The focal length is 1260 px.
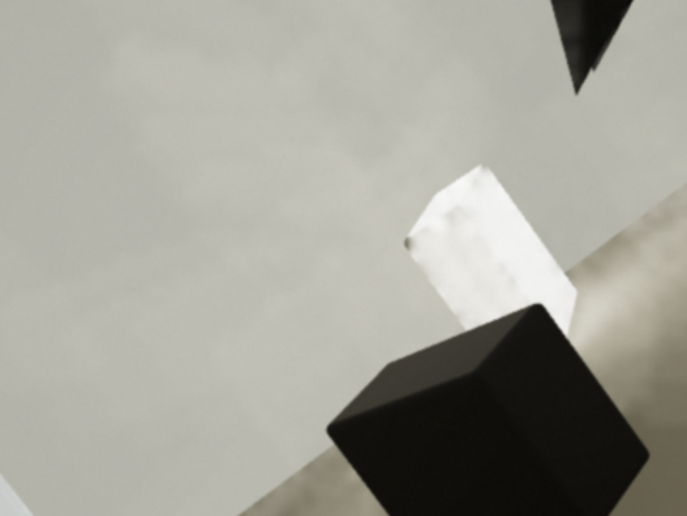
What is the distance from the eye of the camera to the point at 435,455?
634mm

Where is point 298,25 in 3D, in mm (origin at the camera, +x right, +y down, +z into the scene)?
(-39, -201, 1098)

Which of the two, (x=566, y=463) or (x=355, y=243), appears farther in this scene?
(x=355, y=243)

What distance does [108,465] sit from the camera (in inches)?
43.71

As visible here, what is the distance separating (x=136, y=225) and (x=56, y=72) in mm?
148

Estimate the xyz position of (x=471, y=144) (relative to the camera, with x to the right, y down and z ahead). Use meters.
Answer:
(0.112, -0.100, 1.120)

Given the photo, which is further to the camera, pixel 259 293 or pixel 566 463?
pixel 259 293

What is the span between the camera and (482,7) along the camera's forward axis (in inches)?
43.78

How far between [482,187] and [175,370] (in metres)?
0.341

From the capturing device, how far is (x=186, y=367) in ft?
3.643

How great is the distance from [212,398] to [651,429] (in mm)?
527

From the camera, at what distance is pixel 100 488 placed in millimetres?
1111

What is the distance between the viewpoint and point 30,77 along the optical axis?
1.080 metres

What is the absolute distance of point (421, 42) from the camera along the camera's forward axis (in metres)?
1.109

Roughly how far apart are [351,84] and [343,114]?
0.087ft

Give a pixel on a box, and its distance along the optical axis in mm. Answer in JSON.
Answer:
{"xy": [480, 242], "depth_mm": 871}

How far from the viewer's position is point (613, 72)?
1.127 m
